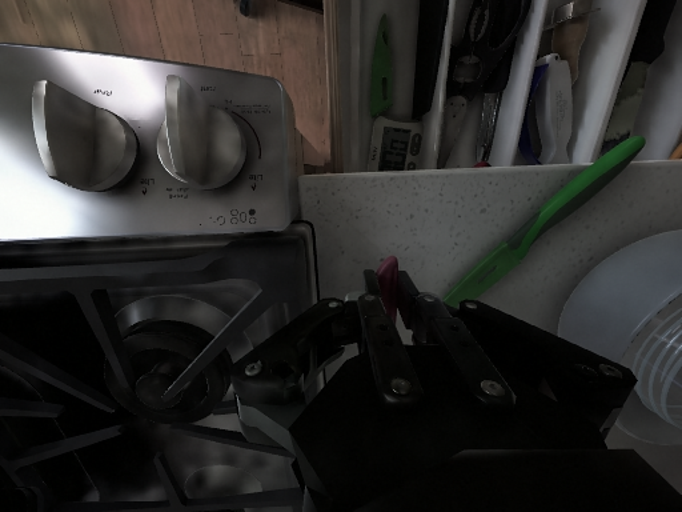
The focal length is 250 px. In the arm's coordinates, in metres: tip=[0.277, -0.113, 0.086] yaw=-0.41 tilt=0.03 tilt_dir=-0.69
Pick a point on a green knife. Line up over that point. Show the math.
Green knife: pixel (606, 167)
Where the gripper would land: (373, 261)
Error right in the image ≈ 0.161 m
Error up in the image ≈ 0.076 m
Image right, in the arm's axes = (cos(yaw), sin(yaw)) = (cos(-0.41), sin(-0.41)) = (0.917, -0.399)
Image up, in the arm's axes = (-sin(yaw), cos(yaw)) = (0.399, 0.917)
Move = error right * image right + error up * image up = 0.161 * (0.917, -0.399) + 0.076 * (0.399, 0.917) = (0.178, 0.005) m
New position = tip + move = (0.277, -0.113) + (0.178, 0.005) = (0.455, -0.108) m
Length of the move = sqrt(0.178^2 + 0.005^2) = 0.178 m
Lined up to begin with (within 0.02 m)? 0.178 >= 0.02, so no
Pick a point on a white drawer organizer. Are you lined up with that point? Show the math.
White drawer organizer: pixel (405, 58)
Where the gripper would land: (373, 261)
Error right in the image ≈ 0.051 m
Error up in the image ≈ 0.194 m
Image right, in the arm's axes = (cos(yaw), sin(yaw)) = (cos(-0.41), sin(-0.41)) = (0.917, -0.399)
Image up, in the arm's axes = (-sin(yaw), cos(yaw)) = (0.399, 0.917)
Move = error right * image right + error up * image up = 0.051 * (0.917, -0.399) + 0.194 * (0.399, 0.917) = (0.124, 0.158) m
New position = tip + move = (0.277, -0.113) + (0.124, 0.158) = (0.401, 0.045) m
Length of the move = sqrt(0.124^2 + 0.158^2) = 0.201 m
Lined up (within 0.02 m)? 0.201 >= 0.02, so no
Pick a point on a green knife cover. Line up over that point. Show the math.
Green knife cover: pixel (384, 68)
Where the gripper would land: (373, 261)
Error right in the image ≈ 0.025 m
Error up in the image ≈ 0.182 m
Image right, in the arm's axes = (cos(yaw), sin(yaw)) = (cos(-0.41), sin(-0.41)) = (0.917, -0.399)
Image up, in the arm's axes = (-sin(yaw), cos(yaw)) = (0.399, 0.917)
Move = error right * image right + error up * image up = 0.025 * (0.917, -0.399) + 0.182 * (0.399, 0.917) = (0.096, 0.157) m
New position = tip + move = (0.277, -0.113) + (0.096, 0.157) = (0.373, 0.044) m
Length of the move = sqrt(0.096^2 + 0.157^2) = 0.184 m
Lined up to begin with (within 0.02 m)? 0.184 >= 0.02, so no
